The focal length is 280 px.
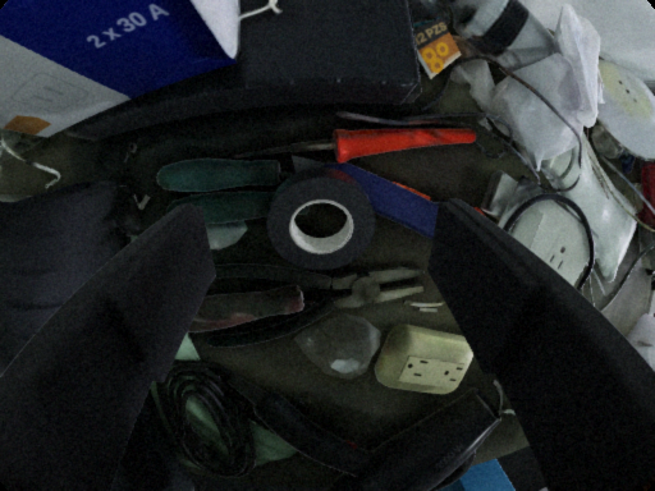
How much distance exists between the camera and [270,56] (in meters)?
0.165

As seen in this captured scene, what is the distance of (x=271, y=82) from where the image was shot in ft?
0.559

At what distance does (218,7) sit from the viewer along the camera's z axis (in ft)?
0.370

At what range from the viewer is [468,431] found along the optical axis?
0.202 metres

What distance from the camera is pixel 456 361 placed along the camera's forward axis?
22.9 centimetres

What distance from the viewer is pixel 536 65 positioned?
0.149 metres

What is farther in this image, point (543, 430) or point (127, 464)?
point (127, 464)

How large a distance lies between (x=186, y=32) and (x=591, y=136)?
1.421 ft

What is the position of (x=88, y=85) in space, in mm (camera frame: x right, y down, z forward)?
(-165, -111, 119)

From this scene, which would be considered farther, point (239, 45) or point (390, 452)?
point (390, 452)

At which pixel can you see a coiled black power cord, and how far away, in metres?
(187,370), 0.235 metres

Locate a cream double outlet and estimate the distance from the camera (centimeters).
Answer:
[447,366], 22.7 centimeters

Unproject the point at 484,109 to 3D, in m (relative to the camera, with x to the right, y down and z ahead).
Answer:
(0.154, -0.134, 0.220)

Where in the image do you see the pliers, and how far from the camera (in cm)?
(362, 285), 23.5 cm

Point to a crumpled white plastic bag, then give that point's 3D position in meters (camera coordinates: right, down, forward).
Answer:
(567, 87), at (0.208, -0.137, 0.149)

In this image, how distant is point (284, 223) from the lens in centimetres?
19.9

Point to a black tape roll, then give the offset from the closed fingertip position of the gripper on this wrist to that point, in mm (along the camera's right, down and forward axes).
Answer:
(316, 253), offset (-7, 8, 141)

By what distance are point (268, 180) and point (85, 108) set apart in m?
0.177

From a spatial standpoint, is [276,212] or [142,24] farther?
[276,212]

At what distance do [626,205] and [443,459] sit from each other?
1.323 feet

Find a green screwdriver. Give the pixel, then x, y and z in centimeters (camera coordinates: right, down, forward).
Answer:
(197,174), at (-10.5, -5.7, 20.3)

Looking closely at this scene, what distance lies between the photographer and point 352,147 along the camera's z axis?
0.671ft

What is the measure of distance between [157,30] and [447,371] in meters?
0.339
